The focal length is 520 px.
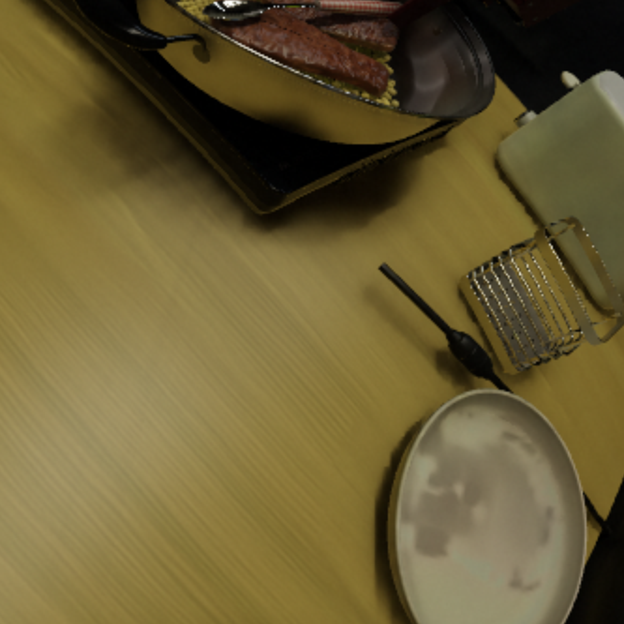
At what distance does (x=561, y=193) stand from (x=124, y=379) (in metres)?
0.47

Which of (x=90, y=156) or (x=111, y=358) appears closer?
(x=111, y=358)

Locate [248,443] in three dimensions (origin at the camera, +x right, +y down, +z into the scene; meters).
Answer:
(-0.038, 0.078, 0.301)

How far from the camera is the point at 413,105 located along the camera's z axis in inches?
15.98

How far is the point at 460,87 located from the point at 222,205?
8.16 inches

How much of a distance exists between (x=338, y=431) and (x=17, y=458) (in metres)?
0.20

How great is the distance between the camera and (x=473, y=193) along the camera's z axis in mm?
511

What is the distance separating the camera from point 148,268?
0.32m

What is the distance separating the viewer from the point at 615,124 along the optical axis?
1.408 feet

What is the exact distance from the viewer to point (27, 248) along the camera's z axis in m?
0.29

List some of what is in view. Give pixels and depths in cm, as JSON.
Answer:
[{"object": "silver wire basket", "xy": [512, 360], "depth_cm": 42.8}, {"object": "white plate", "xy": [488, 490], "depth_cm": 36.9}, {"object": "silver steel pot", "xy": [458, 62], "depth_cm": 39.3}]

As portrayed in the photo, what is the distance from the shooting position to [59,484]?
0.797ft

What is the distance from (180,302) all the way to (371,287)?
147 millimetres

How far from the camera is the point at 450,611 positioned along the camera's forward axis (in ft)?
1.03

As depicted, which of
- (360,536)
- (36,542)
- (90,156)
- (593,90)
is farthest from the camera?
(593,90)

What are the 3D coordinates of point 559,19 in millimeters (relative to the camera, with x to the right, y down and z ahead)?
(468, -602, 838)

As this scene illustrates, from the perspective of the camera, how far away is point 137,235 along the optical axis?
1.066 ft

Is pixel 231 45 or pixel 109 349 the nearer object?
pixel 231 45
